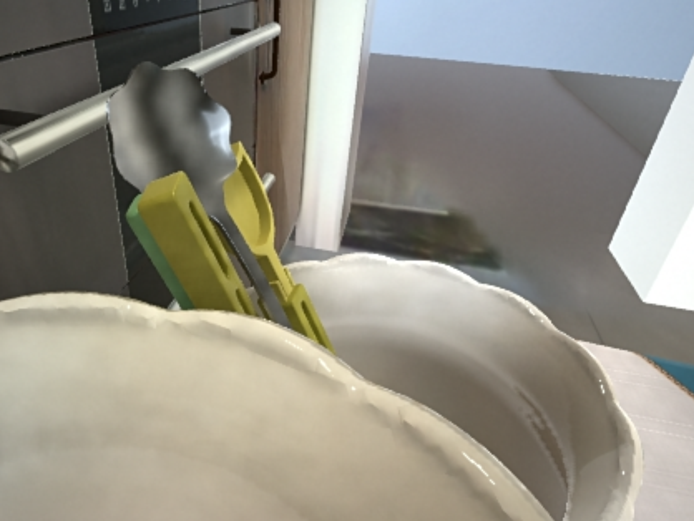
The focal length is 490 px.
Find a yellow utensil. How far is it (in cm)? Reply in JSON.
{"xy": [173, 211], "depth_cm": 7.0}
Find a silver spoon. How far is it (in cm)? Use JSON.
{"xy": [176, 123], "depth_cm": 8.9}
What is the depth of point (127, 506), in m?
0.07
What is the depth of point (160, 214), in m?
0.07
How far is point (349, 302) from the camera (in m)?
0.14
